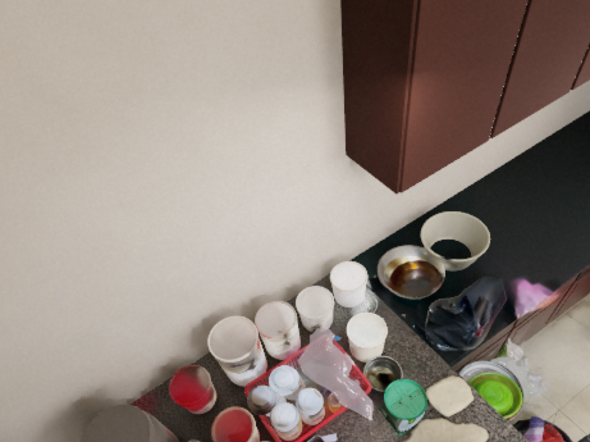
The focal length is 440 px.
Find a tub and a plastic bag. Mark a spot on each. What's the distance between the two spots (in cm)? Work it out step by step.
Tub: at (362, 328), depth ≈ 195.6 cm
Plastic bag: at (329, 364), depth ≈ 188.4 cm
Difference in the image plane ≈ 21.5 cm
Depth difference = 195.6 − 188.4 = 7.2 cm
Straight-line distance = √(difference in the image plane² + depth difference²) = √(21.5² + 7.2²) = 22.7 cm
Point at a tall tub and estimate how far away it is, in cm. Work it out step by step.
Location: (238, 335)
Edges: (218, 362), (258, 335)
Span in pixels = √((258 − 218)² + (362 − 335)²) = 48 px
Real span ≈ 20.5 cm
Distance from the camera = focal length × real span / span in pixels = 440 × 20.5 / 48 = 187.9 cm
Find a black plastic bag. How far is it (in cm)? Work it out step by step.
Location: (474, 313)
Edges: (458, 296), (481, 341)
Span in pixels = √((481 − 458)² + (341 − 296)²) = 51 px
Real span ≈ 22.6 cm
Distance from the camera = focal length × real span / span in pixels = 440 × 22.6 / 51 = 195.0 cm
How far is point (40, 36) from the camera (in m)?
1.011
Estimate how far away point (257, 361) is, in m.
1.943
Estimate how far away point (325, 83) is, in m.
1.553
